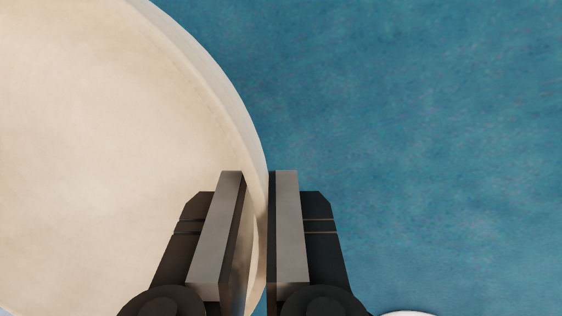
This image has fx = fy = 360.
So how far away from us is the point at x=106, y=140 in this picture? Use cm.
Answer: 13.4
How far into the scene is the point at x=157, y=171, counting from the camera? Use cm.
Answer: 13.5
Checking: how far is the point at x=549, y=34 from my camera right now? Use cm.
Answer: 14.9
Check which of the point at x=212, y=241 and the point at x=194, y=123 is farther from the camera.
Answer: point at x=194, y=123
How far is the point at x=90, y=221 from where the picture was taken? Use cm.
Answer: 14.0
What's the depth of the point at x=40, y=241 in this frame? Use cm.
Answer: 13.2
